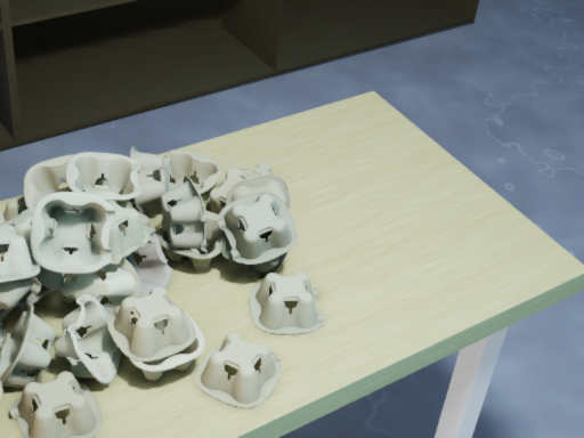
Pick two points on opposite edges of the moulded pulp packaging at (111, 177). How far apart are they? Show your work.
Real size ≈ 11.1 cm
Edge pixels: (67, 164), (140, 186)
Apparent size = sqrt((140 - 67)^2 + (186 - 164)^2) = 76 px
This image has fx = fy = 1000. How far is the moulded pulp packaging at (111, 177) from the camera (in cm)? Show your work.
Depth = focal length * real size / apparent size = 1000 * 11.1 / 76 = 146.1 cm
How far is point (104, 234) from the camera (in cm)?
134.4
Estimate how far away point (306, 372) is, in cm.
140.0
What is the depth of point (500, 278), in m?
1.587
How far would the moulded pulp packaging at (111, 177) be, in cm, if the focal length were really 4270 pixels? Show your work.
Depth = focal length * real size / apparent size = 4270 * 11.1 / 76 = 623.6 cm
